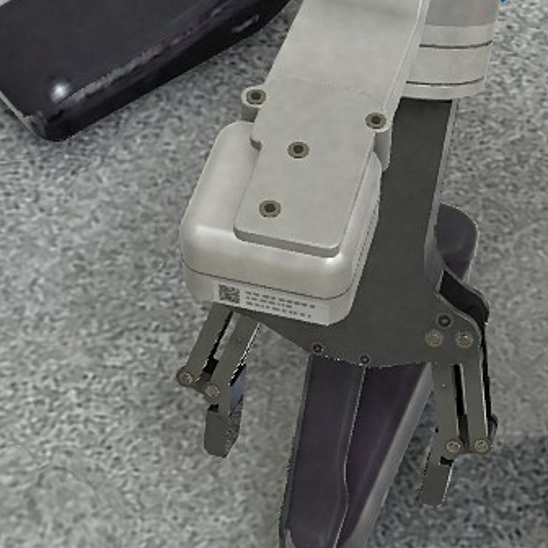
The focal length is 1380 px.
The glossy black block at pixel (323, 499) closer than 10 in to the lens? Return a boolean.

false

Could you check which is nearer to the camera, the point at (473, 62) or the point at (256, 424)?

point at (473, 62)

Please compute the straight-line distance between the glossy black block at pixel (323, 499) and the point at (30, 258). Answer in inches.

8.6

